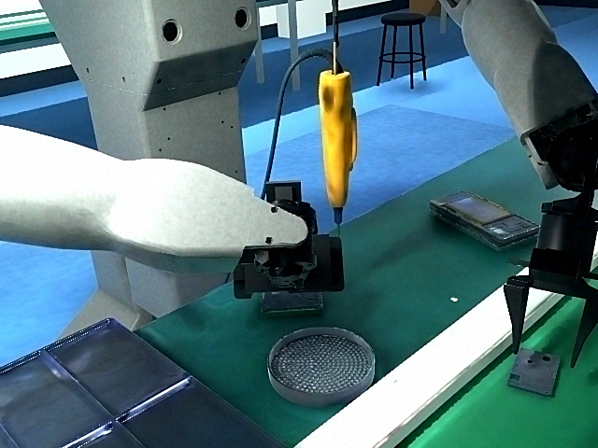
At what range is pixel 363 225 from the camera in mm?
1043

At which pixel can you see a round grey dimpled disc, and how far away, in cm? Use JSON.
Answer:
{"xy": [349, 377], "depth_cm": 69.1}

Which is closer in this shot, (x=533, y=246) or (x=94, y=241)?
(x=94, y=241)

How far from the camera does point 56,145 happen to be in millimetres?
579

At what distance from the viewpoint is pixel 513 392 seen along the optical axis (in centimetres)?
67.5

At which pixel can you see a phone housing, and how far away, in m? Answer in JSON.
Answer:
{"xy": [503, 221], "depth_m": 0.977}

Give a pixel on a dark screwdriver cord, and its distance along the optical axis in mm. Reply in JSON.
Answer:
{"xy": [322, 51], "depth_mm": 741}

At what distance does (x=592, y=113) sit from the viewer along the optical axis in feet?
2.200

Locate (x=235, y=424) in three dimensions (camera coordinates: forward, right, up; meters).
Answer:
(0.595, -0.059, -0.187)

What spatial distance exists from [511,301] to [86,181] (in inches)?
17.50

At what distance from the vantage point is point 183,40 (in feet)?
2.767

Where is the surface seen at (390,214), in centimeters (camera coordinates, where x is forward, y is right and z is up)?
(107.6, 15.4, 1.7)

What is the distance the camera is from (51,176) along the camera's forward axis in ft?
1.828

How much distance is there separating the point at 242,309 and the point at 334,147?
24.5 centimetres

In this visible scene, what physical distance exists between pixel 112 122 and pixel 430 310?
54.1 cm

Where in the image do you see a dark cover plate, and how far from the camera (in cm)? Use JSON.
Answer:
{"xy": [539, 370], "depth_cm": 69.9}

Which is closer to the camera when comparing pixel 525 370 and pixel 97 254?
pixel 525 370

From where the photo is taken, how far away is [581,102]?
68.7 centimetres

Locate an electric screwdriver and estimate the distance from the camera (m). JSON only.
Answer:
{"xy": [338, 111], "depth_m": 0.751}

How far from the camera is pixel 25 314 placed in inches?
86.36

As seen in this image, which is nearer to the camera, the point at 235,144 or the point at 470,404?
the point at 470,404

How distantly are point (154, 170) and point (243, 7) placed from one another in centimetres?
40.9
